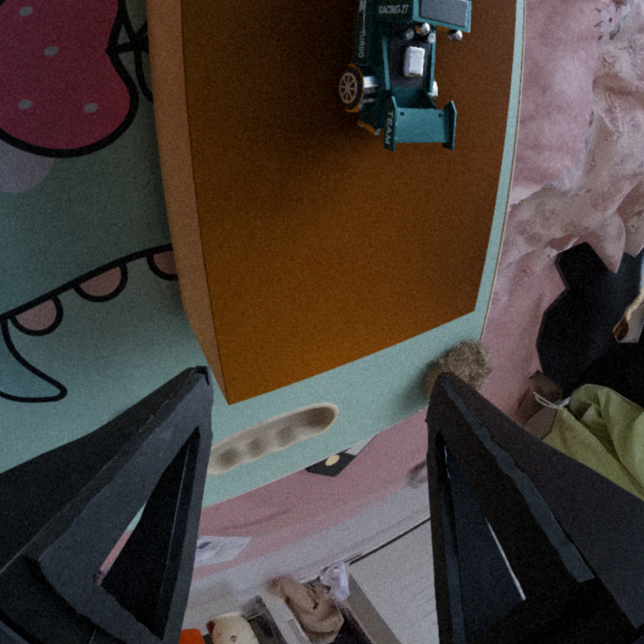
Input: Measure the straight-line distance from the mug near [239, 641] to the surface at [165, 423]. Report lengths in cm. Digits only.
Output: 83.2
Input: Measure the straight-line distance from the fuzzy brown ball near [473, 364] to the surface at [162, 276]. Report lengths in cm. Digits only.
Output: 25.3
Input: Measure the straight-line distance from the surface at [60, 334] to the surface at [224, 52]. Report lengths in cm. Digits only.
Output: 15.4
Input: Measure the straight-line distance from the surface at [461, 12] to the surface at [378, 411]. Report lengths in cm. Digits only.
Output: 29.9
Input: Which is further into the scene, the mug near [239, 641] or the fuzzy brown ball near [473, 364]?
Output: mug
Input: How far from the camera would you say the surface at [461, 12] is (cm)? Digits only.
Output: 8.9
Input: From where this photo was taken, how far away is the surface at [165, 423] (cm)? Digits only.
Output: 7.1
Input: Let me know the depth of the surface at [314, 362]. Report lengths in cm. Digits only.
Output: 17.1
